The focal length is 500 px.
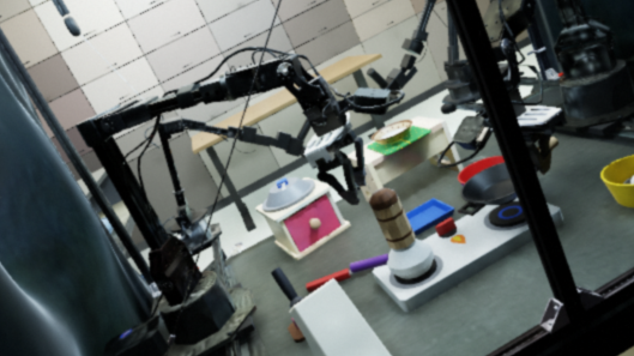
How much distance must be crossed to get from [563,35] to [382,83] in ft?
1.694

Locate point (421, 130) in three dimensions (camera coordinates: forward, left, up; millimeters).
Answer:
(1116, -231, 107)

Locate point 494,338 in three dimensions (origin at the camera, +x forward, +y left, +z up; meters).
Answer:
(0.659, -0.229, -0.208)

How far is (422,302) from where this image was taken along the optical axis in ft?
2.552

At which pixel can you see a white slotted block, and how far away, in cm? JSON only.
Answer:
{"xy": [354, 337], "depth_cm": 66.4}

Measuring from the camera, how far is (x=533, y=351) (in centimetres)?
60.7

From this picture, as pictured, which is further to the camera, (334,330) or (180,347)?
(180,347)

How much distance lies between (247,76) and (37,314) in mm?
452

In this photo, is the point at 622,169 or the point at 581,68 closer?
the point at 622,169

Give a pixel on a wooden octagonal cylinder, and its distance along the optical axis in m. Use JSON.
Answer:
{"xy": [393, 223], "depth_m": 0.777}

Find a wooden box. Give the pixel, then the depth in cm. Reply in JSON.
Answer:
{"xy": [315, 223], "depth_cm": 109.0}

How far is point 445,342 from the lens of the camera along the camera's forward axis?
2.265ft

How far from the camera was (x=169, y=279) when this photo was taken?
88.0 cm

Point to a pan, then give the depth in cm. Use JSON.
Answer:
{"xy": [494, 187], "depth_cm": 86.3}

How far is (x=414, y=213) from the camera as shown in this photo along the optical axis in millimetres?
1049

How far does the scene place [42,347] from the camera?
63.4 cm

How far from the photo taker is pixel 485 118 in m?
0.805

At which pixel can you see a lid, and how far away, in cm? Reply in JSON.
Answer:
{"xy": [287, 187], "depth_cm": 112.3}

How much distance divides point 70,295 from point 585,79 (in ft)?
3.617

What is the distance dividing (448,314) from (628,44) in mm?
843

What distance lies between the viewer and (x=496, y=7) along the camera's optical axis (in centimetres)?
81.0
